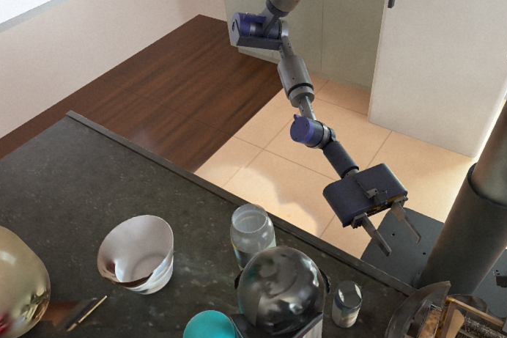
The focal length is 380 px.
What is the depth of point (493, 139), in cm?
80.5
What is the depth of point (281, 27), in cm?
102.5
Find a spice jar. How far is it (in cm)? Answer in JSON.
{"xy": [344, 319], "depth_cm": 74.1}
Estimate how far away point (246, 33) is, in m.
0.988
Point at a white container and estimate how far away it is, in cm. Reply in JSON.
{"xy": [142, 237], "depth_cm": 89.4}
